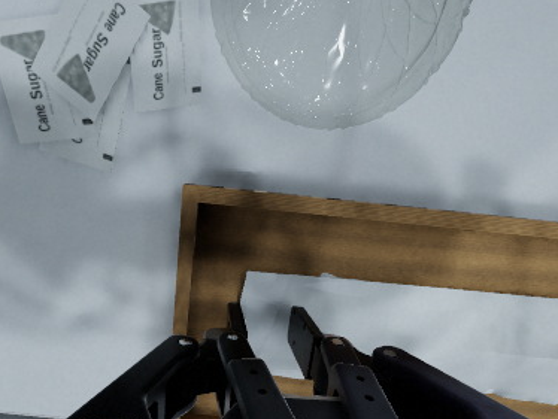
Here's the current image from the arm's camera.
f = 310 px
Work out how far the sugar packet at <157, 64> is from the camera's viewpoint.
around 16.3 cm
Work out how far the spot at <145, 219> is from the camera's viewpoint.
around 16.9 cm
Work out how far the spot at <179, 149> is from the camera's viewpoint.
around 17.2 cm
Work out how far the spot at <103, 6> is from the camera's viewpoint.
around 15.3 cm
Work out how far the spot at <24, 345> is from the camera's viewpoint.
around 15.5 cm
